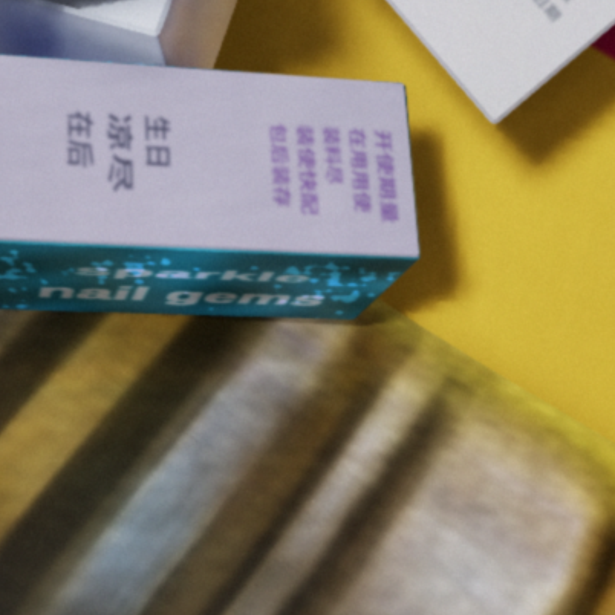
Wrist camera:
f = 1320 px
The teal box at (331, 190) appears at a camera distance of 191 millimeters.
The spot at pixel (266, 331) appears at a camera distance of 217 millimeters.
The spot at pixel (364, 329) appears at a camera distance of 226 millimeters.
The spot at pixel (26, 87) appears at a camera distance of 182 millimeters.
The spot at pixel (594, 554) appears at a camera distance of 213 millimeters.
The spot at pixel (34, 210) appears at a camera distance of 177 millimeters.
